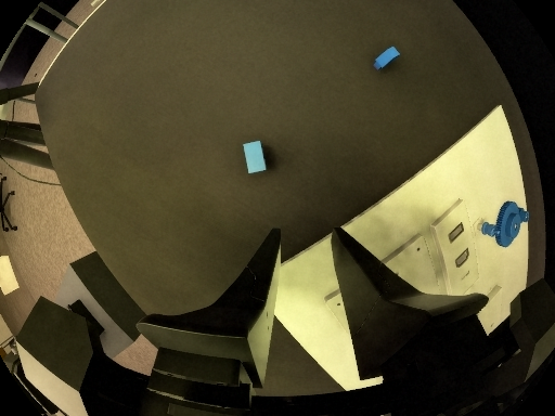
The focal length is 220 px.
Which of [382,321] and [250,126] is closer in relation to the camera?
[382,321]

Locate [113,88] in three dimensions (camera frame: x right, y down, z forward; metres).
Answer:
(-0.175, -0.128, 0.159)

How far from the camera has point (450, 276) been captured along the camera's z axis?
0.574ft

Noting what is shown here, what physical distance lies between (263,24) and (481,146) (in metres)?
0.268

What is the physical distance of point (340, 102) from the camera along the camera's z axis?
16.5 centimetres

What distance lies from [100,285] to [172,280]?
156mm

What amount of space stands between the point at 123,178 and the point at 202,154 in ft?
0.293

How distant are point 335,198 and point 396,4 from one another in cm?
24.7

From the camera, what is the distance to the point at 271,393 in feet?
0.709

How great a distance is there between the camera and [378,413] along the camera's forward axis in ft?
0.094

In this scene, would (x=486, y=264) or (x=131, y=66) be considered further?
(x=486, y=264)

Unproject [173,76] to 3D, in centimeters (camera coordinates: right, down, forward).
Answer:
(-9.6, -12.3, 16.0)

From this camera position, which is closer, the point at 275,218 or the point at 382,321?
the point at 382,321

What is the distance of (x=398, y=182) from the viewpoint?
0.575 ft

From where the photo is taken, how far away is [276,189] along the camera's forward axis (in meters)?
0.176

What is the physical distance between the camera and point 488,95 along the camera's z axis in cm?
15.7

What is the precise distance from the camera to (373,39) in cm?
15.4
